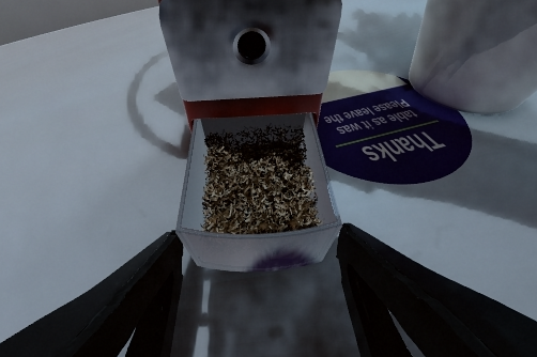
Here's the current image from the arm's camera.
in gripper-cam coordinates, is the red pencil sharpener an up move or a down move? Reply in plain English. To be aimed dead at the red pencil sharpener, I should move in my camera view up.
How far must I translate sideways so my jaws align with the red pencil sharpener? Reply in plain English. The side-to-side move that centers the gripper on the red pencil sharpener is 0.2 centimetres right.
